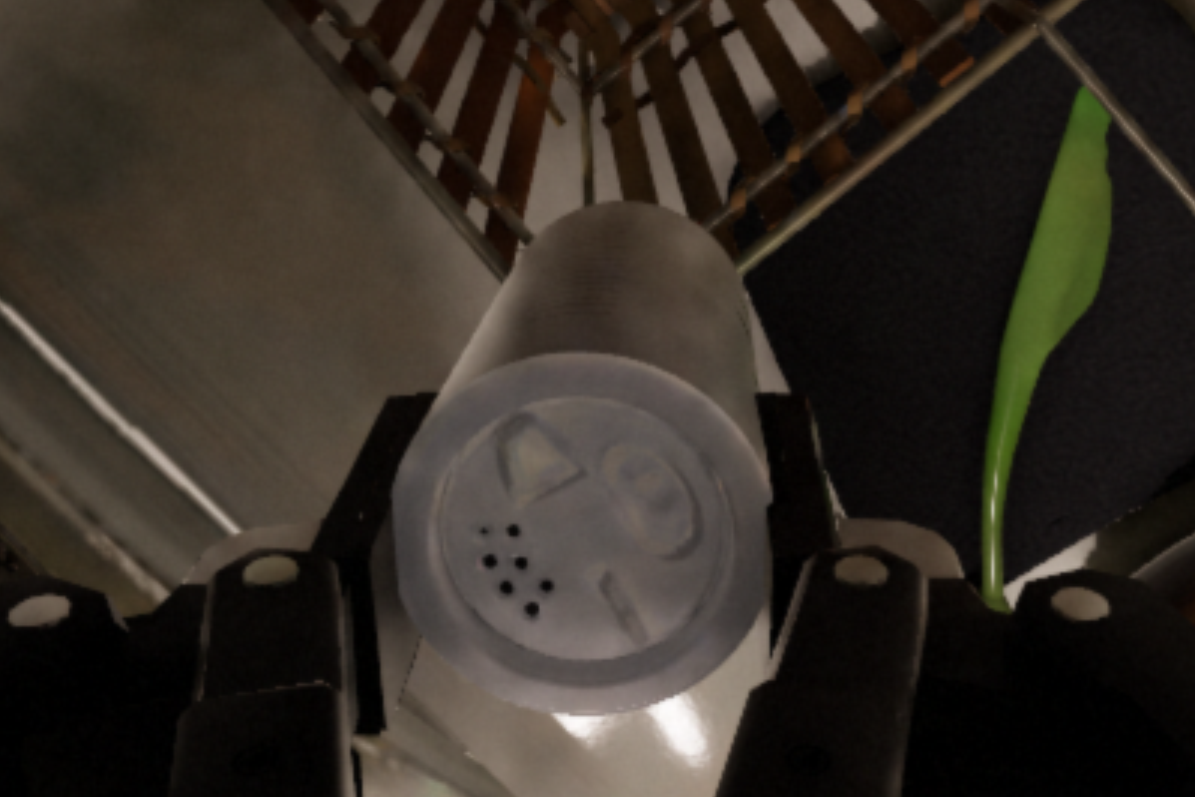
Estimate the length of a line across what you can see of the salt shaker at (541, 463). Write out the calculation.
Physical size ≈ 3.8 cm
Edge pixels: (395, 475), (763, 445)
Size in pixels = √((763 − 395)² + (475 − 445)²) = 369 px
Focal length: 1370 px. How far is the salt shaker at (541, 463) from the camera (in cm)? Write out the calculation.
Distance from the camera = focal length × physical size / size in pixels = 1370 × 3.8 / 369 = 14.1 cm
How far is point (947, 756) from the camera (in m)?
0.121
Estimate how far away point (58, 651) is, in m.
0.114
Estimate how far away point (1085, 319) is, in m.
0.370
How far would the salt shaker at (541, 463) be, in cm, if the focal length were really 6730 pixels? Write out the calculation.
Distance from the camera = focal length × physical size / size in pixels = 6730 × 3.8 / 369 = 69.3 cm
